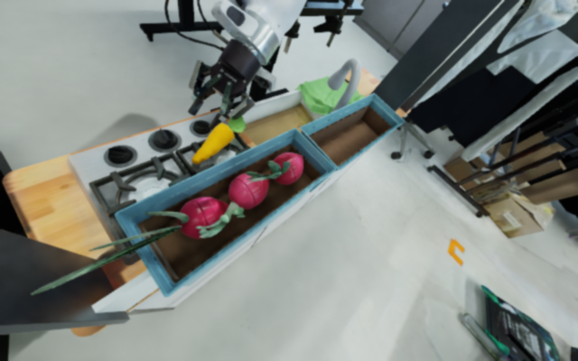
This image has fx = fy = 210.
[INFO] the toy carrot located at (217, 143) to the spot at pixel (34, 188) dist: 28.5 centimetres
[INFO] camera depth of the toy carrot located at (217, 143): 40.3 centimetres
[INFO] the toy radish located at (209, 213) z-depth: 23.1 centimetres
